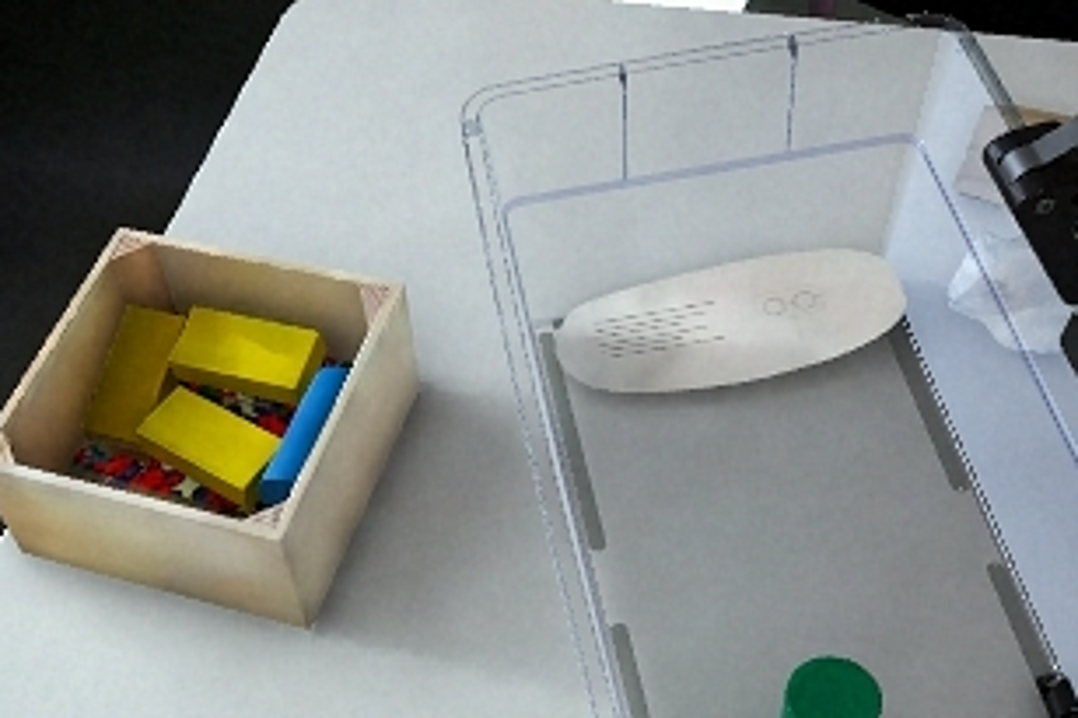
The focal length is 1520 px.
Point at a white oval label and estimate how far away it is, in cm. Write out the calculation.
Location: (757, 299)
Edges: (564, 368), (902, 287)
Span in the image = √((902 − 564)² + (368 − 287)²) = 348 px
Actual span ≈ 14.5 cm
Depth = focal length × actual span / span in the image = 1520 × 14.5 / 348 = 63.3 cm
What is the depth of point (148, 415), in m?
0.643
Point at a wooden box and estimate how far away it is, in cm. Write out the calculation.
Location: (113, 530)
Edges: (28, 368), (384, 464)
Span in the image = √((384 − 28)² + (464 − 368)²) = 369 px
Actual span ≈ 14.8 cm
Depth = focal length × actual span / span in the image = 1520 × 14.8 / 369 = 61.0 cm
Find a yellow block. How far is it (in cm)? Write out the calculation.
Location: (124, 404)
Edges: (114, 444), (165, 312)
Span in the image = √((165 − 114)² + (444 − 312)²) = 142 px
Actual span ≈ 6.2 cm
Depth = focal length × actual span / span in the image = 1520 × 6.2 / 142 = 66.4 cm
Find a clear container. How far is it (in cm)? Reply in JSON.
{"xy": [677, 555], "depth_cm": 59.0}
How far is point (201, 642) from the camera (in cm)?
59.8
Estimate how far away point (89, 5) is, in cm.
128.5
